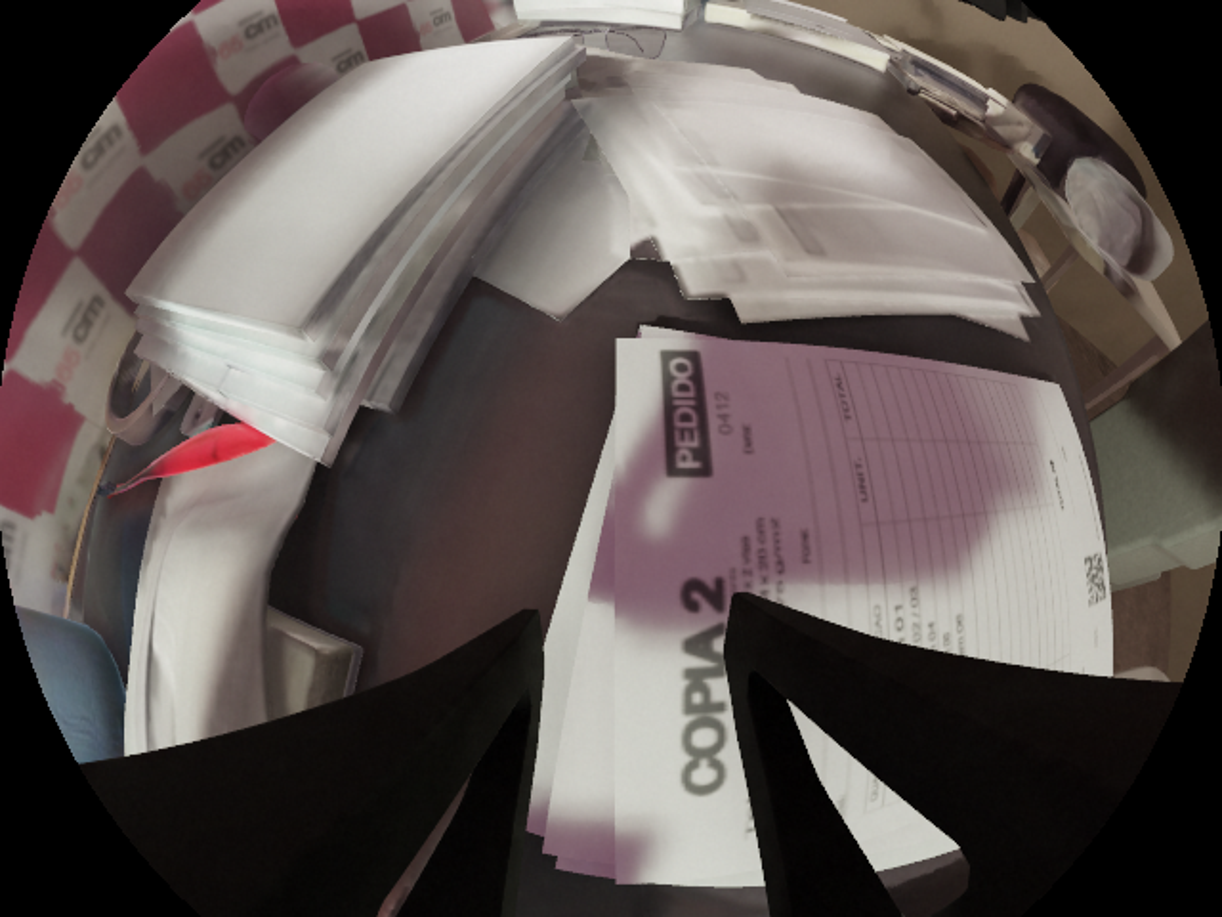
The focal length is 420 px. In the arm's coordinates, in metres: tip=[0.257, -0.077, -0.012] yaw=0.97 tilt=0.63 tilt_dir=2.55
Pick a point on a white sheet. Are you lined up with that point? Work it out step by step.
White sheet: at (539, 256)
Going straight down, the gripper lands at: (631, 630)
Gap right in the image ≈ -0.029 m
Gap up in the image ≈ 0.115 m
Image right, in the arm's axes = (cos(yaw), sin(yaw)) = (cos(0.97), sin(0.97)) = (0.565, 0.825)
Image up, in the arm's axes = (-sin(yaw), cos(yaw)) = (-0.825, 0.565)
Move = gap right × image right + gap up × image up = -0.029 × (0.565, 0.825) + 0.115 × (-0.825, 0.565) = (-0.111, 0.041) m
Target = tip + move = (0.257, -0.077) + (-0.111, 0.041) = (0.146, -0.036) m
Length of the move = √((-0.111)² + 0.041²) = 0.118 m
Lined up (within 0.02 m)? 0.118 ≥ 0.02, so no
